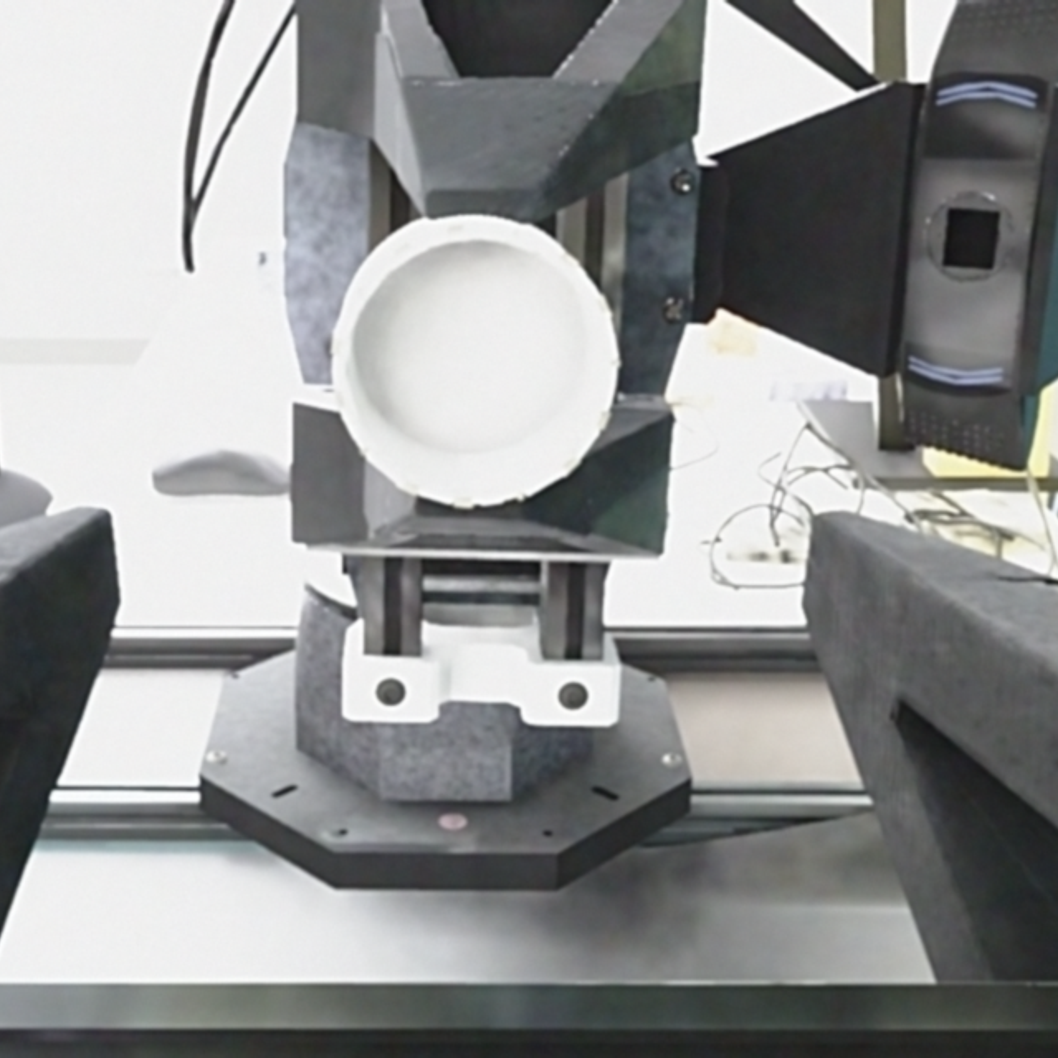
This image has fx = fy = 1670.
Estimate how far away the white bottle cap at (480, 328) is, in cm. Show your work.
Real span ~ 3.1 cm
Edges: (446, 502), (502, 220)
Span in pixels = sqrt((502 - 446)**2 + (502 - 220)**2) = 288 px
Depth = focal length * real span / span in pixels = 1670 * 3.1 / 288 = 18.0 cm
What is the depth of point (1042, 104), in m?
0.301
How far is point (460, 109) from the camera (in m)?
0.198
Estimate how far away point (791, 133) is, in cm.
31.2
